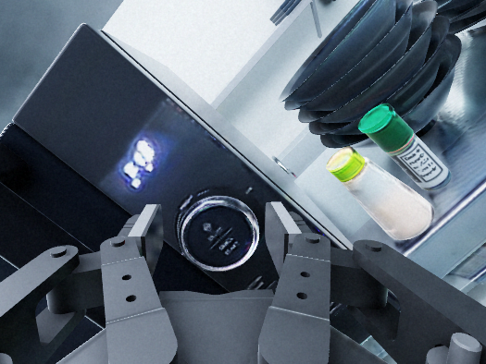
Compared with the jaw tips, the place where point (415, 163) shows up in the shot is higher.
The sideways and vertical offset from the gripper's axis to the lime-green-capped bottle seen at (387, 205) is 5.5 inches to the right and 1.0 inches down.
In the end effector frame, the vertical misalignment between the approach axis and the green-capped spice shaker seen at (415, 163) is 0.2 inches up.
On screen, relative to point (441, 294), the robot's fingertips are higher.
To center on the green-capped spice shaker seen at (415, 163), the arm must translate right.
